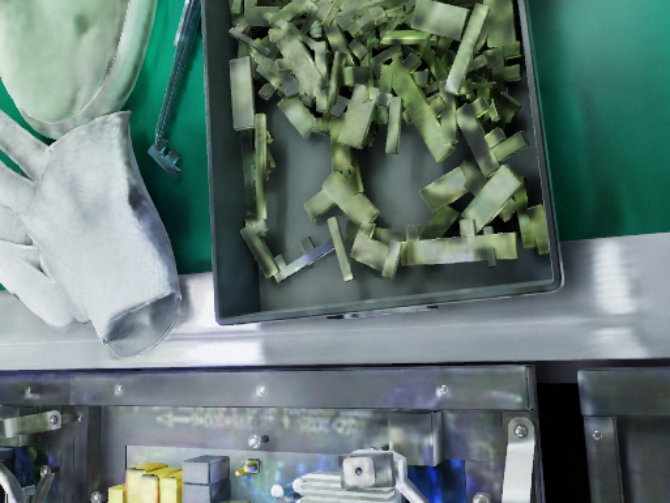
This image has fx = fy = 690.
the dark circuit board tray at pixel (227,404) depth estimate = 39.9 cm.
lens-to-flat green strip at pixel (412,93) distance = 34.6 cm.
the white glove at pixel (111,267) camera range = 41.0 cm.
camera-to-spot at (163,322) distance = 42.1 cm.
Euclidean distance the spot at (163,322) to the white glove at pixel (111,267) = 4.6 cm.
